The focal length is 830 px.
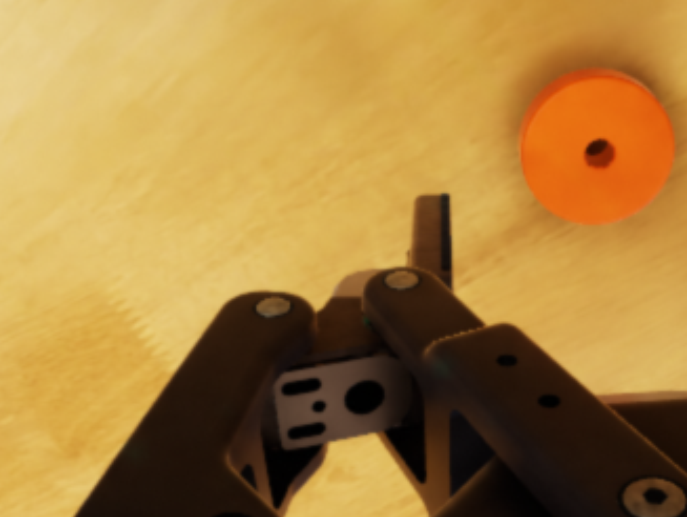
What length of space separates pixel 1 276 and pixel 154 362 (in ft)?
0.169

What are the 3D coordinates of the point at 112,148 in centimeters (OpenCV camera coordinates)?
(-6.0, -2.7, 20.7)

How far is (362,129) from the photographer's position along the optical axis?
0.197 metres

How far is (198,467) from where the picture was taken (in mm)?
87

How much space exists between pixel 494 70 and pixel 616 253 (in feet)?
0.188

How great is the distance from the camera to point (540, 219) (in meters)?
0.201

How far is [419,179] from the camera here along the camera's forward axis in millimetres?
200

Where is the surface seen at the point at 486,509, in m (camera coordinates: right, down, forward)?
(0.014, 0.026, 0.081)

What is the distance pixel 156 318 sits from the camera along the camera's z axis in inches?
8.97

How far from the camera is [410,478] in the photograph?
4.64 inches

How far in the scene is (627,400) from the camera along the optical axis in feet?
0.317

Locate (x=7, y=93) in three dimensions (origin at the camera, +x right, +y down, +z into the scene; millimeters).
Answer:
(-90, -41, 205)

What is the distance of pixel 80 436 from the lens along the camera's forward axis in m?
0.251

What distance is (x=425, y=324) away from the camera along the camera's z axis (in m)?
0.110

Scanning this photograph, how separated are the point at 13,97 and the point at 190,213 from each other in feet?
0.185

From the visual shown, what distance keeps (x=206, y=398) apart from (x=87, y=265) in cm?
13.7
